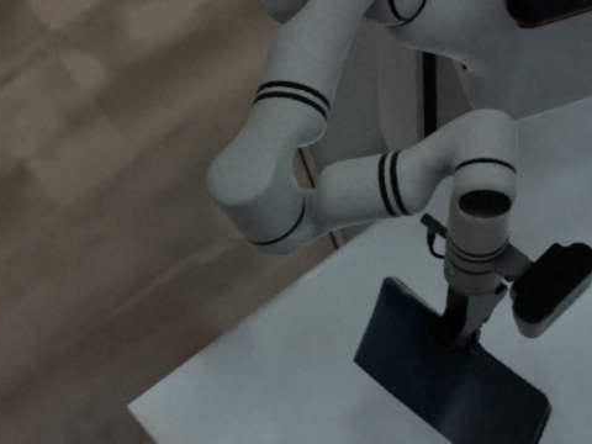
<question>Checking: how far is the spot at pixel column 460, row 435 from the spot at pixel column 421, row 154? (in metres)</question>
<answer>The straight-line distance between the spot at pixel column 460, row 435 and the spot at pixel column 421, row 154 is 0.45 m.</answer>
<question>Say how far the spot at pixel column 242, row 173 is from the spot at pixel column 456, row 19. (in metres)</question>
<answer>The segment joining the spot at pixel column 242, row 173 and the spot at pixel column 456, row 19 has a length of 0.33 m.</answer>
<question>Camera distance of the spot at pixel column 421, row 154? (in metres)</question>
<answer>The estimated depth of the spot at pixel column 421, row 154 from the camera is 2.82 m.</answer>
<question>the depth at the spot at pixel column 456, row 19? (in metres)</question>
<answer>Looking through the camera, the spot at pixel column 456, row 19 is about 3.05 m away.</answer>
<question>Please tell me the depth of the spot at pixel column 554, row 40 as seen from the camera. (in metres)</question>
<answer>The spot at pixel column 554, row 40 has a depth from the camera of 3.11 m.</answer>
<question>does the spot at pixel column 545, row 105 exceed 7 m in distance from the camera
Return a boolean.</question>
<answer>False</answer>
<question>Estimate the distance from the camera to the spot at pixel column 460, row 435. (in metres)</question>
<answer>The range from the camera to the spot at pixel column 460, row 435 is 3.17 m.</answer>
